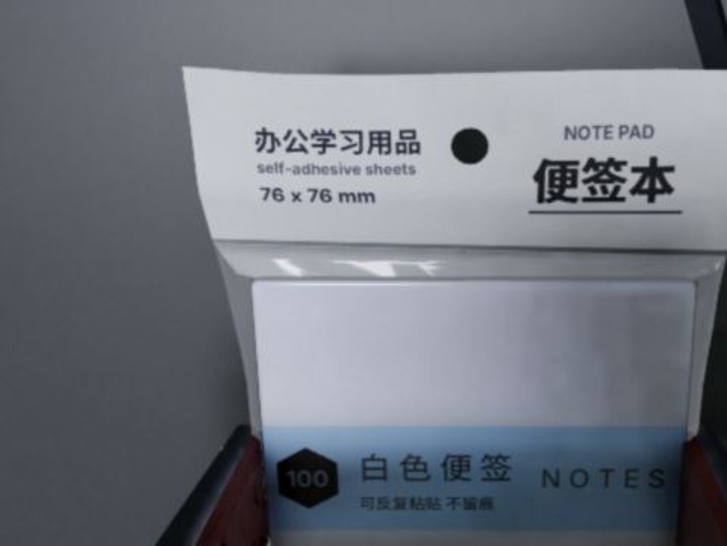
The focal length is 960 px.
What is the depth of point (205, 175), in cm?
15.7
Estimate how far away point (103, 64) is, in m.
0.231
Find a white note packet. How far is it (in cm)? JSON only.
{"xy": [538, 316], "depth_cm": 16.7}
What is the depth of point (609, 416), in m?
0.173
